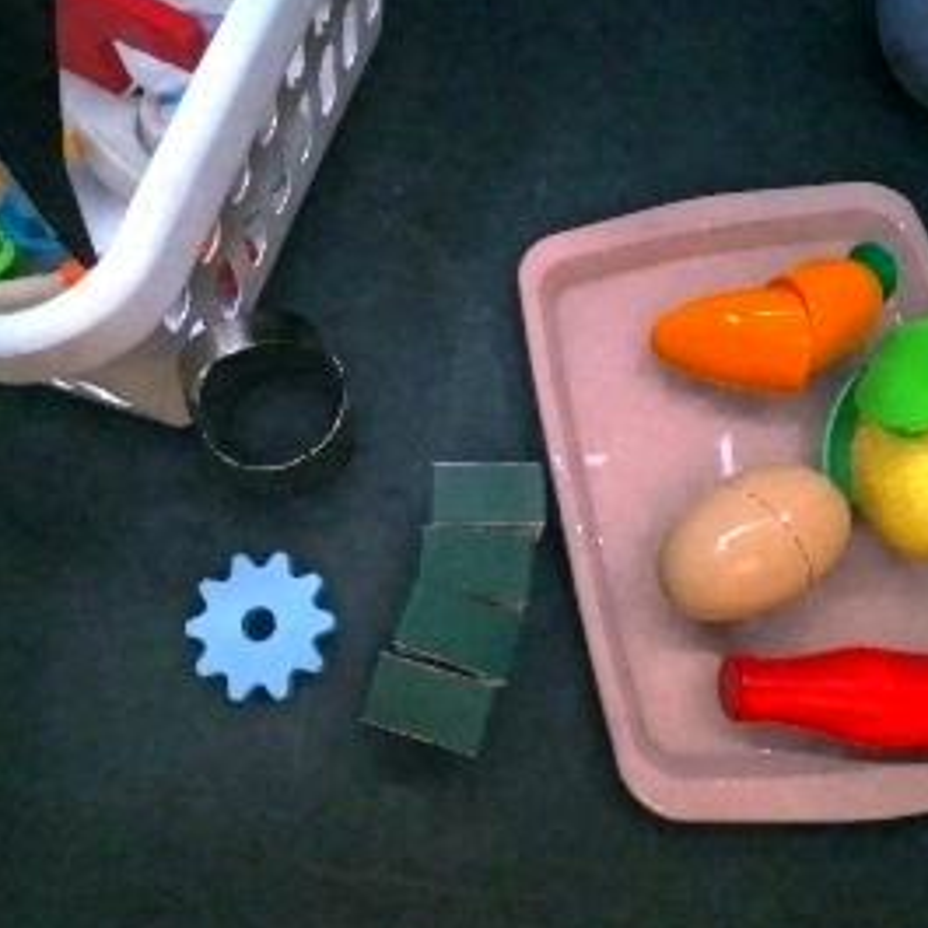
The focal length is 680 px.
[request] Quick question, how long is the dark green segmented toy at (418, 702), in centimetres? No need to be exact.
[reply] It measures roughly 4 cm.
[request] The dark green segmented toy at (418, 702) is how far from the camera, in centimetres? No need to be exact.
[reply] About 20 cm from the camera.
[request] The light blue toy gear at (225, 649) is how far from the camera, in centimetres? No need to be exact.
[reply] 24 cm, roughly.
[request] If you measured straight from the green block at (495, 635) to the dark green segmented toy at (418, 702) with a ruler, what would you get, in centimetres? No need to be exact.
[reply] Estimated: 3 cm.
[request] Grasp planning: width of the dark green segmented toy at (418, 702), in centimetres? No need to be exact.
[reply] Best guess: 2 cm.
